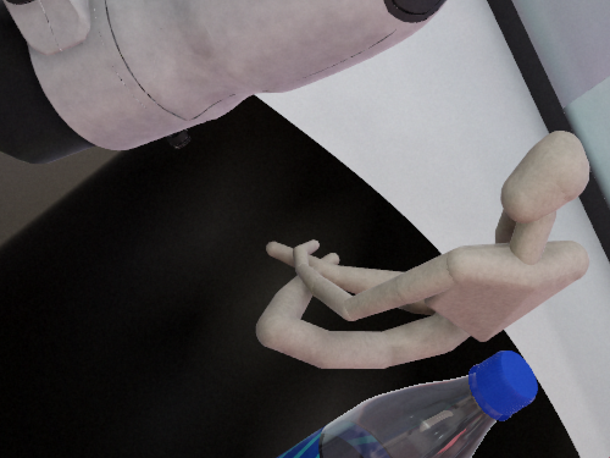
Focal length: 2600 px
[request] Which of these is closer to the viewer: the spot at (x=118, y=115) or the beige figure sculpture located at (x=499, y=282)?
[reply] The spot at (x=118, y=115).
[request] Along the viewing direction, how far away is the spot at (x=428, y=332)? In cm, please. No need to be exact. Say it as you would aloud.
[reply] One hundred sixty-two centimetres.
[request] Camera-to-spot at (x=560, y=293) range? In cm, please. No need to be exact. Say it as you would aloud.
[reply] Two hundred seventy-one centimetres.
[request] Estimate the distance between the camera and the spot at (x=153, y=4). In cm, please. No need to be exact. Say it as you would aloud.
[reply] One hundred five centimetres.
